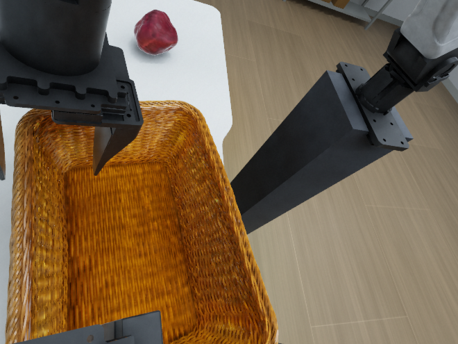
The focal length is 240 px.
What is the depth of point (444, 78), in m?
0.338
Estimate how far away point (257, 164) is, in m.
0.688
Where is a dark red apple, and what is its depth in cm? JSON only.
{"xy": [150, 33], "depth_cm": 42.0}
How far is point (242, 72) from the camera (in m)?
1.832
